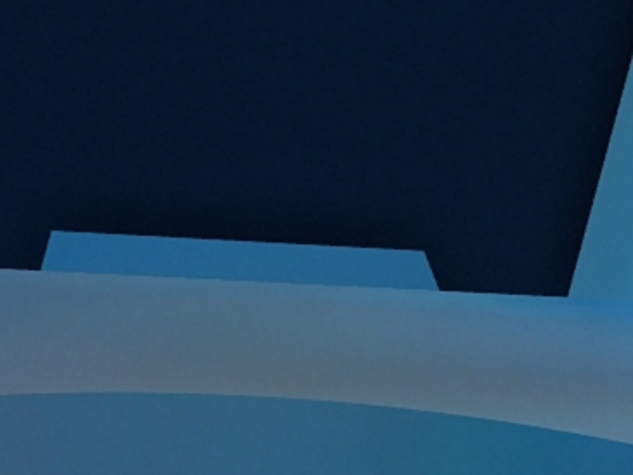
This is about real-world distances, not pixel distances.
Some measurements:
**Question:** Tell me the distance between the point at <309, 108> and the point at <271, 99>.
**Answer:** 3 mm.

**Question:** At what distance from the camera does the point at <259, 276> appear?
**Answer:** 60 mm.

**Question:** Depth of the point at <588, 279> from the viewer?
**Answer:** 77 mm.

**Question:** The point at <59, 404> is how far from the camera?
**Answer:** 36 mm.

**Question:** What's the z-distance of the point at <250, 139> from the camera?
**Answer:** 74 mm.

